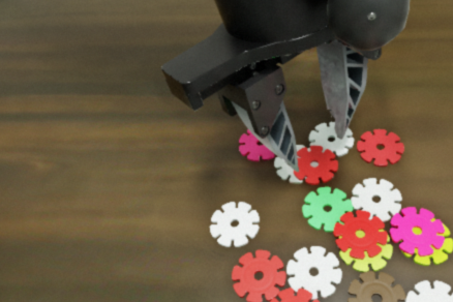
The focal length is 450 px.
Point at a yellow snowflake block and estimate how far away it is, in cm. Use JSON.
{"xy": [438, 258], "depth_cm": 26.1}
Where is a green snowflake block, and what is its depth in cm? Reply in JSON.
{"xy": [316, 204], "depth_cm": 29.1}
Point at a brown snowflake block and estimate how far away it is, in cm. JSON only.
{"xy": [364, 297], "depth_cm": 25.0}
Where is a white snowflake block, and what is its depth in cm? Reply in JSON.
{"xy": [380, 188], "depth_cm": 29.3}
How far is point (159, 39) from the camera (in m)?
0.420
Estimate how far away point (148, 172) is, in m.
0.323
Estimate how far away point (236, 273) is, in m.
0.266
